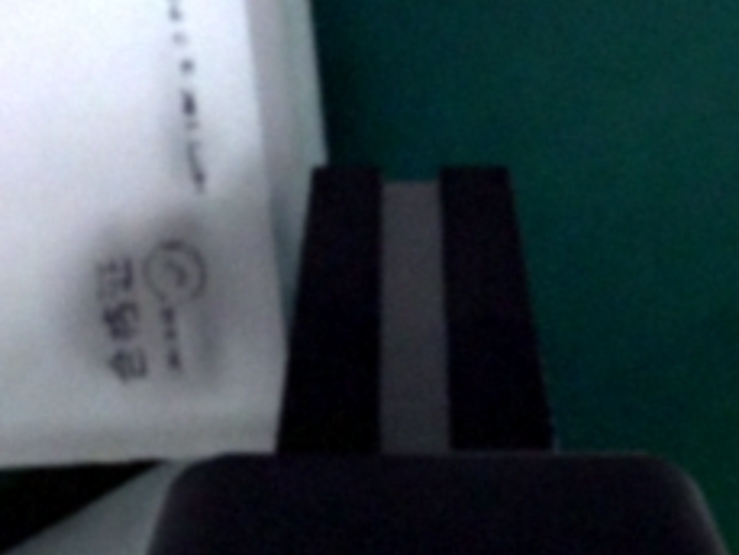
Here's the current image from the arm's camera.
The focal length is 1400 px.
**Question:** Distance of the point at (46, 137) from the lens in cm? Tell me briefly.
**Answer:** The point at (46, 137) sits about 14.7 cm away.

**Question:** what is distance of the point at (382, 221) to the camera
Use cm. Tell me briefly.
**Answer:** The point at (382, 221) sits about 12.3 cm away.

**Question:** Could you work out the distance between the point at (275, 24) and the point at (117, 427) in cm? Tell me briefly.
**Answer:** Approximately 4.8 cm.

**Question:** Distance from camera: which is greater, the point at (275, 24) or the point at (417, 240)? Tell me briefly.
**Answer:** The point at (275, 24) lies farther out.

**Question:** Which is closer to the camera if you compare the point at (630, 414) and the point at (117, 427)? Tell me briefly.
**Answer:** The nearer one is the point at (117, 427).

**Question:** The point at (46, 137) and the point at (630, 414): distance in cm? Tell me briefly.
**Answer:** My estimate is 9.2 cm.

